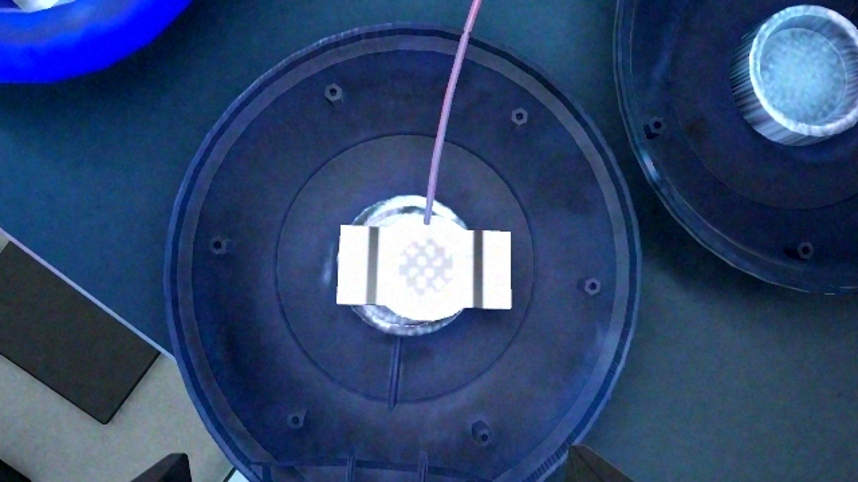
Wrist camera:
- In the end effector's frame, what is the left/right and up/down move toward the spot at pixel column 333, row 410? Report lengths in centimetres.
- 1.2 cm to the left, 1.2 cm down
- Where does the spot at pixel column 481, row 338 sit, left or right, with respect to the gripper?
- Right
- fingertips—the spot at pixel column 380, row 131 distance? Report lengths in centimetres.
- ~7.9 cm
